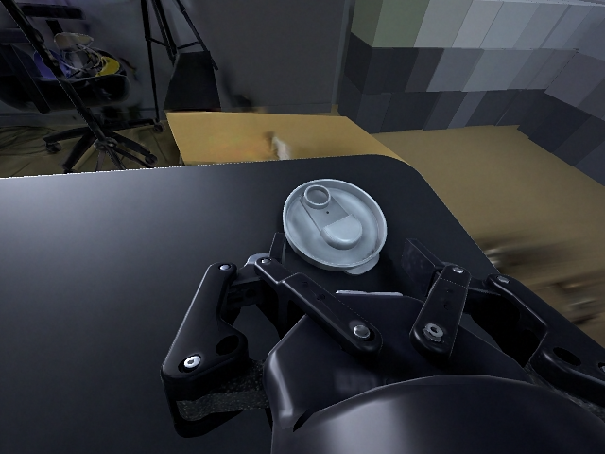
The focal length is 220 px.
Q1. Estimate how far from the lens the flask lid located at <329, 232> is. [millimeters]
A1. It's about 172 millimeters away.

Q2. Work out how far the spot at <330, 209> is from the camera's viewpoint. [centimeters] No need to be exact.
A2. The spot at <330, 209> sits about 19 centimeters away.

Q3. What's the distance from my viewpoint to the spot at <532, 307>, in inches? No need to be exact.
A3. It's about 4 inches away.

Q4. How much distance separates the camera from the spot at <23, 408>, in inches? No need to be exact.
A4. That's 4 inches.

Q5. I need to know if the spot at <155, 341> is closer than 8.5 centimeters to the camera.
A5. no

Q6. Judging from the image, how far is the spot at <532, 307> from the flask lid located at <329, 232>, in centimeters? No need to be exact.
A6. They're about 11 centimeters apart.

